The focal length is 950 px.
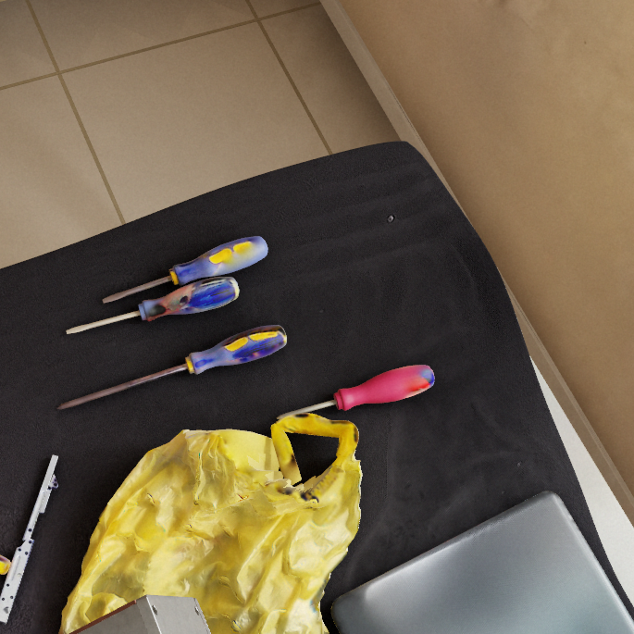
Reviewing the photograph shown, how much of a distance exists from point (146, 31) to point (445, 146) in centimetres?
71.2

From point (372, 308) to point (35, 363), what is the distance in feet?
1.084

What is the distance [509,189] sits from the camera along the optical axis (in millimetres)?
1674

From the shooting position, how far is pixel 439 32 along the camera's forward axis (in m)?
1.715

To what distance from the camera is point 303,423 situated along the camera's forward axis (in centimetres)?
86.6

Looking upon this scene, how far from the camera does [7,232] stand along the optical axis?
1806 mm

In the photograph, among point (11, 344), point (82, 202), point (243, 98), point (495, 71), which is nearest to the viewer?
point (11, 344)

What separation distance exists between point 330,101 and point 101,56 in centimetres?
49.4

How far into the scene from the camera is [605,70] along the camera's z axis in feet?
4.320

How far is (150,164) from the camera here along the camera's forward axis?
190.7cm

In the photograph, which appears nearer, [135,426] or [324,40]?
[135,426]

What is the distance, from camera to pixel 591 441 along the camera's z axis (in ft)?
5.535

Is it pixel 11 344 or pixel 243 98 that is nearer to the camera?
pixel 11 344

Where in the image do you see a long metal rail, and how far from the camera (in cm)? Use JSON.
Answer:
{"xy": [13, 580], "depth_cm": 80.0}

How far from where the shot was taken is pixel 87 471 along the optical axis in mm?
854

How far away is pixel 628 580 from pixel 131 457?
47.0 centimetres

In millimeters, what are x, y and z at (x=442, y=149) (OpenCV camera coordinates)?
(248, -330, 1860)

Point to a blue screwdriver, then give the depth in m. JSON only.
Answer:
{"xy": [219, 295], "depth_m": 0.914}

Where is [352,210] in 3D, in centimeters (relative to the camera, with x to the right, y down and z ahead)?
(3.7, -11.3, 100.5)
